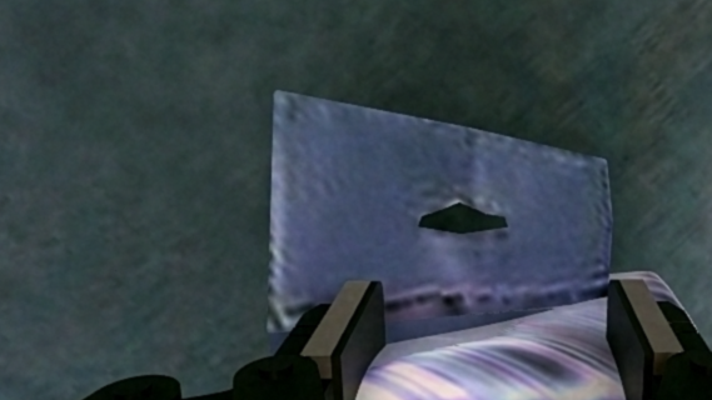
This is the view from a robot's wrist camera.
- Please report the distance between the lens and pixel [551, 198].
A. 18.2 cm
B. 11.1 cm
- A
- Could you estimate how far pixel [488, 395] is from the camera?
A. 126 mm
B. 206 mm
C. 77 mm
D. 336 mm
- A
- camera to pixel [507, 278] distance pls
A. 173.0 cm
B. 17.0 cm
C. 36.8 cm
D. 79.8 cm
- B
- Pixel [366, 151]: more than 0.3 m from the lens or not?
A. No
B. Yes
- A
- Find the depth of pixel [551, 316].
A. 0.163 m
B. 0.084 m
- A
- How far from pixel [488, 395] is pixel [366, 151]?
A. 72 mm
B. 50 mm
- A
